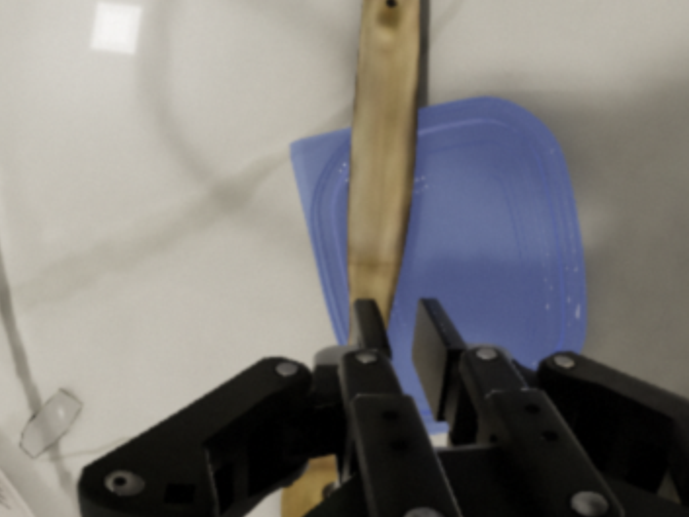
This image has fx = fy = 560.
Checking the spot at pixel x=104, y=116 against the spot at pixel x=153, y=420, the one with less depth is the spot at pixel x=104, y=116.
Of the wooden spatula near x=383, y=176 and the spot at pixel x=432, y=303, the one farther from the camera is the wooden spatula near x=383, y=176.
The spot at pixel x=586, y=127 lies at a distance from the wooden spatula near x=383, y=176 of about 10.2 cm.
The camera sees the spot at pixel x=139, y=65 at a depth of 22.2 cm.
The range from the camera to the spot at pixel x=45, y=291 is 25.3 cm.
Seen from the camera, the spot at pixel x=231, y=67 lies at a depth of 22.5 cm.
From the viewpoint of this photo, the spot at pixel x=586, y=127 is 24.2 cm away.
